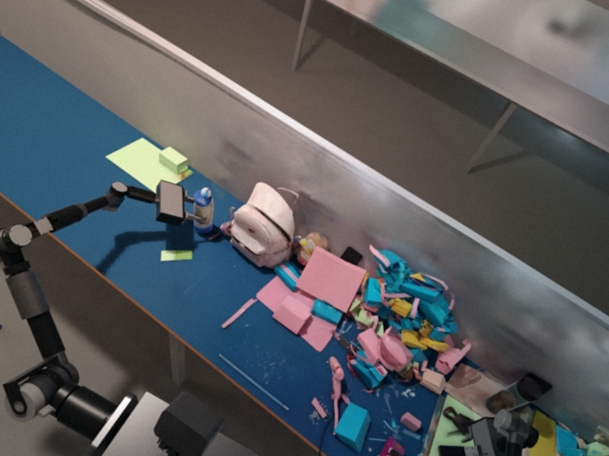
> Taking depth into account, what's the distance between the spot at pixel x=121, y=158 and the blue box at x=349, y=421? Use metres.
1.3
> The clear container at x=499, y=402 — depth? Use metres.
1.4
> If you measured straight from the pinkish-beige sheet at x=477, y=384 to the clear container at x=499, y=402 with a ruler, what would you get? Use metres.
0.1
> which is deeper the pinkish-beige sheet at x=477, y=384 or the spot at pixel x=134, y=411
pinkish-beige sheet at x=477, y=384
> Which one is more in the foreground, the blue box at x=349, y=421 or the spot at pixel x=308, y=240?
blue box at x=349, y=421
> What's the depth of the spot at pixel x=463, y=418 in this frame? Use metres.
1.4
